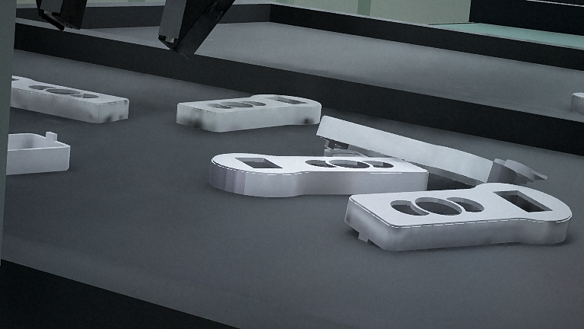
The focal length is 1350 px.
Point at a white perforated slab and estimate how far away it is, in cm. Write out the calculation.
Position in the image: (352, 136)
Edge pixels: (317, 129), (515, 180)
Size in pixels = sqrt((515 - 317)^2 + (180 - 129)^2) = 204 px
True size: about 5.8 cm
Distance = focal length * true size / size in pixels = 1350 * 5.8 / 204 = 38.4 cm
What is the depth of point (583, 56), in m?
0.72
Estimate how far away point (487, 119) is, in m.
0.46
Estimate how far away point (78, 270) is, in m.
0.21
